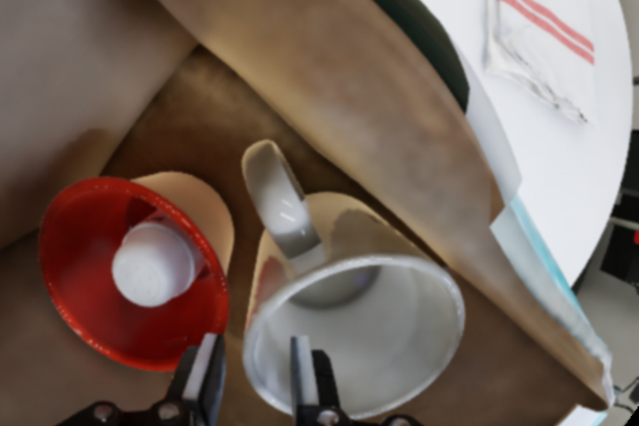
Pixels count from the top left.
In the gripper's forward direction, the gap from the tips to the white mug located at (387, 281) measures 5.7 cm.
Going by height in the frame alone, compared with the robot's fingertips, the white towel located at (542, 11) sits higher.
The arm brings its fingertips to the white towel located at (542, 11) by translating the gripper 22.9 cm to the right, 19.8 cm up and 7.4 cm forward.
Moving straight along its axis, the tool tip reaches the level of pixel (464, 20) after 8.3 cm.
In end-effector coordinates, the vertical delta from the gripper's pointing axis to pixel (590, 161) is 7.2 cm up.
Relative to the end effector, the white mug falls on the right.
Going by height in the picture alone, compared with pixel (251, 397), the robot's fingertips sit higher.
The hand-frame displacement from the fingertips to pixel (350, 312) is 5.3 cm to the right, 2.4 cm down and 6.2 cm forward.
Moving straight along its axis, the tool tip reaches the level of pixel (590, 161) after 8.2 cm.
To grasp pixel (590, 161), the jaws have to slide right.
